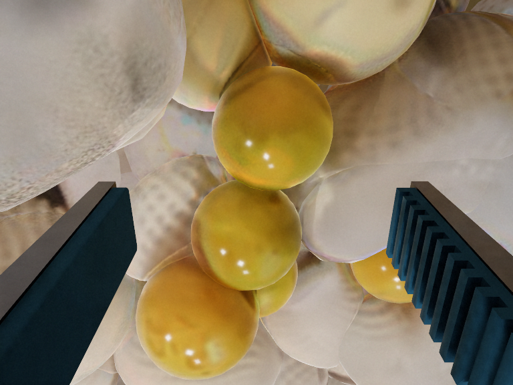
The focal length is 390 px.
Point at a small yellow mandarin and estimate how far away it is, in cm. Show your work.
Location: (236, 215)
Opposite edges: (191, 224), (299, 249)
Size in pixels = √((299 - 191)² + (249 - 224)²) = 111 px
Physical size ≈ 4.7 cm
Depth = focal length · physical size / size in pixels = 390 · 4.7 / 111 = 16.5 cm
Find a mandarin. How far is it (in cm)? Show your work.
Location: (206, 336)
Opposite edges: (142, 290), (245, 354)
Size in pixels = √((245 - 142)² + (354 - 290)²) = 121 px
Physical size ≈ 5.8 cm
Depth = focal length · physical size / size in pixels = 390 · 5.8 / 121 = 18.7 cm
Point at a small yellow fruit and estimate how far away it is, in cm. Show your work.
Location: (271, 125)
Opposite edges: (272, 66), (272, 190)
Size in pixels = 190 - 66 = 124 px
Physical size ≈ 4.7 cm
Depth = focal length · physical size / size in pixels = 390 · 4.7 / 124 = 14.8 cm
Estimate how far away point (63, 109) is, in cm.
8.2
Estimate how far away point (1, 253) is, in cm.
17.9
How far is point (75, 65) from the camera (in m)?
0.077
